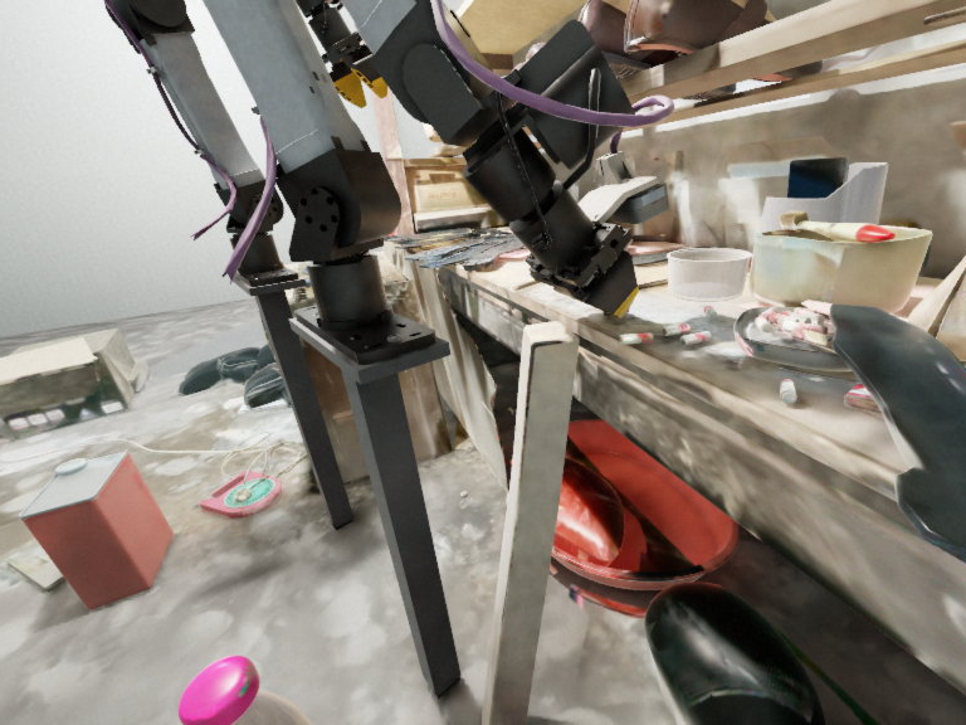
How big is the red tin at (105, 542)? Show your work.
Actual size ~ 28.1 cm
Edge pixels: (62, 464), (134, 593)
Size in pixels = sqrt((134 - 62)**2 + (593 - 464)**2) = 148 px
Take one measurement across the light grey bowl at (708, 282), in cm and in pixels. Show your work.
Actual size ~ 8.2 cm
Edge pixels: (668, 275), (746, 275)
Size in pixels = 746 - 668 = 78 px
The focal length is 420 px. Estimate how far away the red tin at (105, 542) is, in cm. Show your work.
Distance from the camera = focal length * actual size / size in pixels = 420 * 28.1 / 148 = 79.7 cm
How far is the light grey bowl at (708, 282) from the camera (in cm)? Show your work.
Distance from the camera = focal length * actual size / size in pixels = 420 * 8.2 / 78 = 44.2 cm
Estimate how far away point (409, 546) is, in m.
0.507
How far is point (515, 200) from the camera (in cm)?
32.1
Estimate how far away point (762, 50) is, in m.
0.397
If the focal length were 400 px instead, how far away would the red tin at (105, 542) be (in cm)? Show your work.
Distance from the camera = focal length * actual size / size in pixels = 400 * 28.1 / 148 = 75.9 cm
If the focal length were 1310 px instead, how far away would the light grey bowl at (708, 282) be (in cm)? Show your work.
Distance from the camera = focal length * actual size / size in pixels = 1310 * 8.2 / 78 = 137.7 cm
